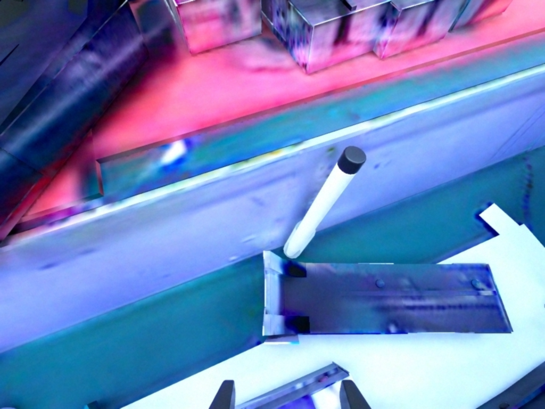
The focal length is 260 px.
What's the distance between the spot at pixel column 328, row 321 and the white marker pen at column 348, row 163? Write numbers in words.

eleven centimetres

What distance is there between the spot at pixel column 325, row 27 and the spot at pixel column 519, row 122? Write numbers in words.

eighteen centimetres

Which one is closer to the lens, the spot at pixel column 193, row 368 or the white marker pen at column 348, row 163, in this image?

the white marker pen at column 348, row 163

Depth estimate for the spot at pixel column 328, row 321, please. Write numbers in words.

sixteen centimetres

